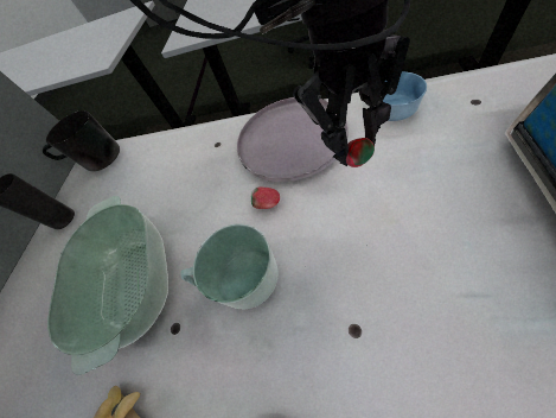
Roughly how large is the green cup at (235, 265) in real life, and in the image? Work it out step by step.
True size ≈ 14.0 cm
Endpoints: (203, 241), (271, 293)
Size in pixels = √((271 - 203)² + (293 - 241)²) = 86 px
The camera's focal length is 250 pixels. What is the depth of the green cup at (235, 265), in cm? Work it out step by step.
Depth = focal length × true size / size in pixels = 250 × 14.0 / 86 = 40.7 cm
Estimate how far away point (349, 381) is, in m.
0.333
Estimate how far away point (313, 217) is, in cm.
47.2
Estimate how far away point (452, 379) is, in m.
0.308
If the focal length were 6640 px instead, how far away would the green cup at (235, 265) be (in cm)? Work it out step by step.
Depth = focal length × true size / size in pixels = 6640 × 14.0 / 86 = 1080.9 cm
